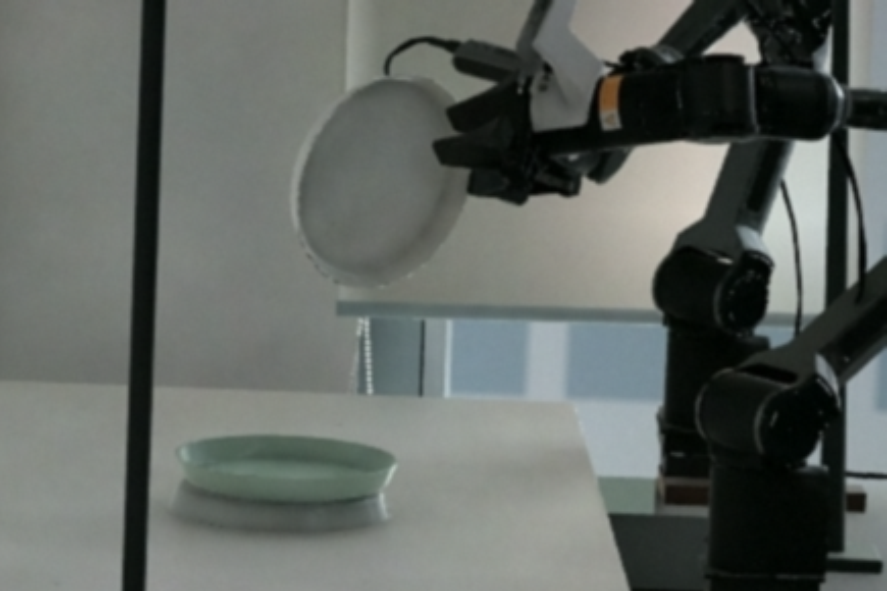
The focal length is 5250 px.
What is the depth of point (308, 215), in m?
4.303
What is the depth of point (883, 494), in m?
4.739
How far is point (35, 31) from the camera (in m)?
4.987
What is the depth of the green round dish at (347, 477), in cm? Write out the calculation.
True size ≈ 17.4 cm
Opposite edges: (179, 462), (391, 473)
Size in pixels = √((391 − 179)² + (473 − 462)²) = 212 px
Depth = focal length × true size ÷ size in pixels = 5250 × 17.4 ÷ 212 = 430.9 cm
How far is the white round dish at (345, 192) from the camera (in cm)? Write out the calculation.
True size ≈ 17.5 cm
Opposite edges: (361, 83), (396, 281)
Size in pixels = √((396 − 361)² + (281 − 83)²) = 201 px
Depth = focal length × true size ÷ size in pixels = 5250 × 17.5 ÷ 201 = 457.1 cm
